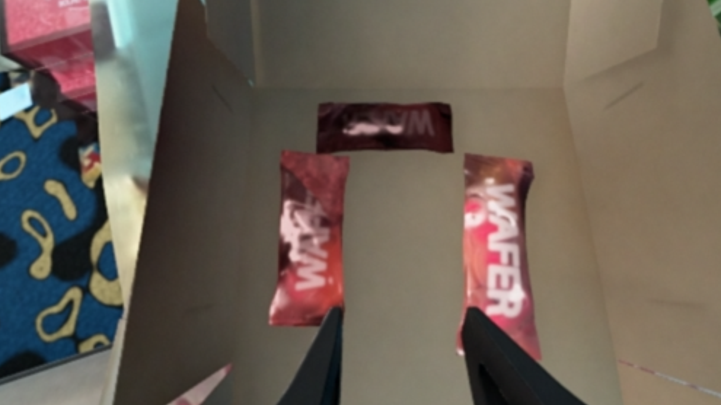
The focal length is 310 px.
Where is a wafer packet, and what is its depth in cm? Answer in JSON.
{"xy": [404, 131], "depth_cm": 16.6}
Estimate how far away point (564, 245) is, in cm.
16.5
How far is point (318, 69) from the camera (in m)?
0.185
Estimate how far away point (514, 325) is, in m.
0.145
